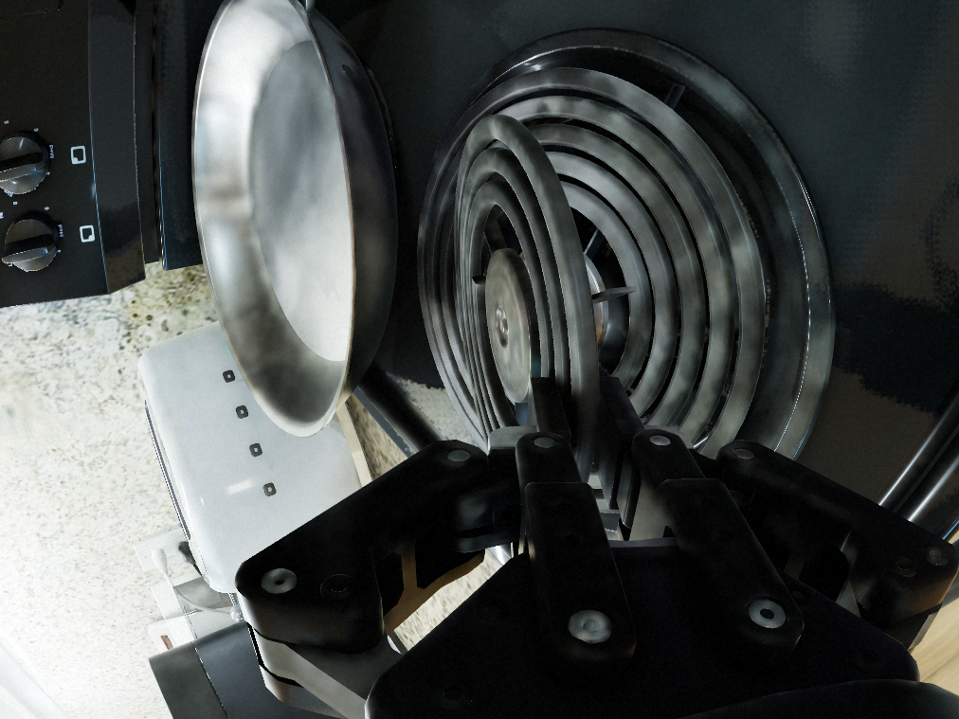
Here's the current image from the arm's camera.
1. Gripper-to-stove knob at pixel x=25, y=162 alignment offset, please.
Left by 38 centimeters, then up by 10 centimeters.
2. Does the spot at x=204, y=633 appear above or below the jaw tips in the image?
Below.
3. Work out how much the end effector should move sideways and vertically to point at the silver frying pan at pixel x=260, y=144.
Left by 21 centimeters, then up by 8 centimeters.
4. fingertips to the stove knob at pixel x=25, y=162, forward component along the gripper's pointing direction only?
22 centimeters.
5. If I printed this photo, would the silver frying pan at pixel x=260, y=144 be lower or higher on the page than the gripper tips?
Higher.
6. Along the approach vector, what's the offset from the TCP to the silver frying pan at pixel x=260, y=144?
32 centimeters.
